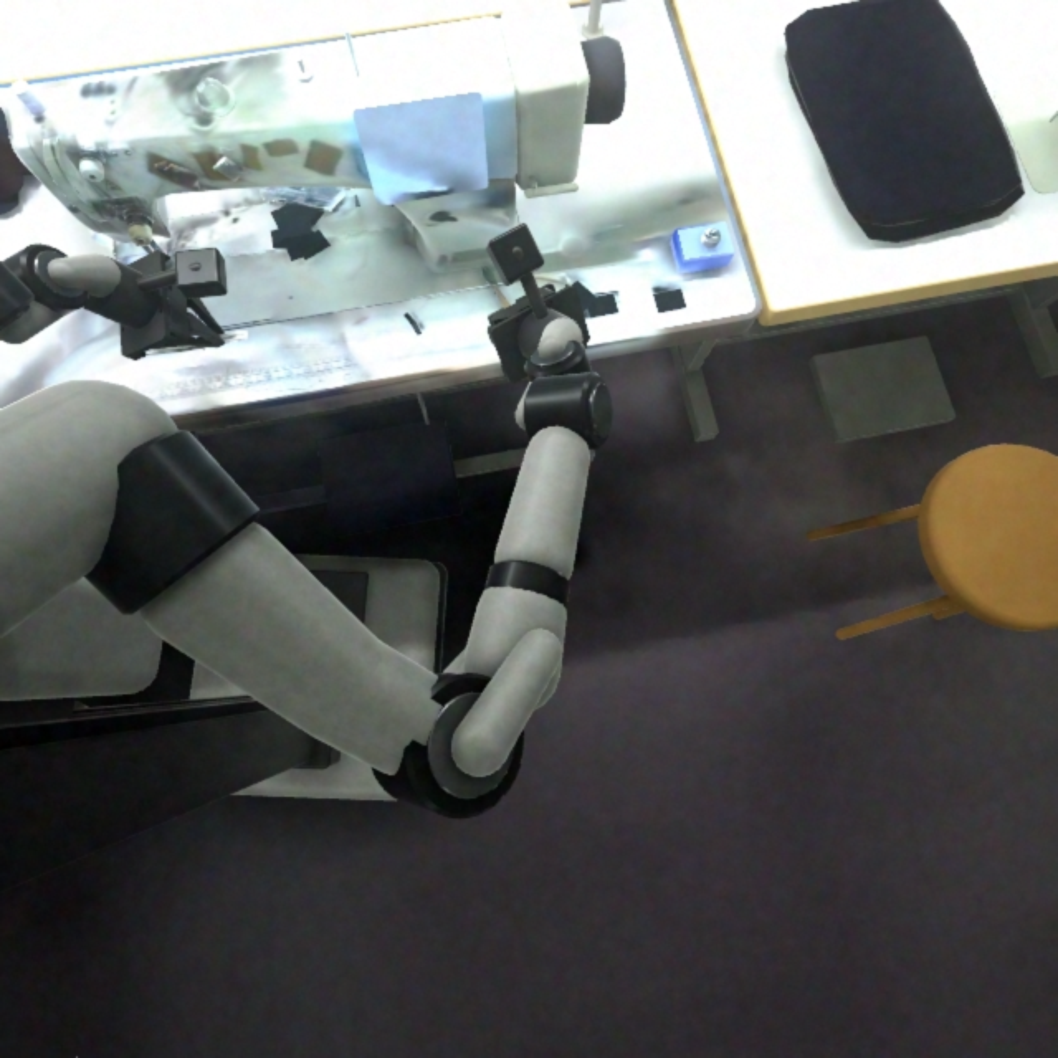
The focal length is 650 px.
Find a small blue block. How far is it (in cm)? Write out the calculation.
Pixel: (723, 255)
Opposite edges: (672, 252), (732, 242)
Size in the image = sqrt((732 - 672)**2 + (252 - 242)**2) = 61 px
Physical size ~ 7.5 cm
Depth = focal length * physical size / size in the image = 650 * 7.5 / 61 = 79.9 cm
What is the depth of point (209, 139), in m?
0.608
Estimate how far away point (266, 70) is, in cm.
61.7
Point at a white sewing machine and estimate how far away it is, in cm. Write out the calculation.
Pixel: (501, 124)
Opposite edges: (71, 214), (583, 132)
Size in the image = sqrt((583 - 71)**2 + (214 - 132)**2) = 519 px
Physical size ~ 52.1 cm
Depth = focal length * physical size / size in the image = 650 * 52.1 / 519 = 65.3 cm
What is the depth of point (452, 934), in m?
1.344
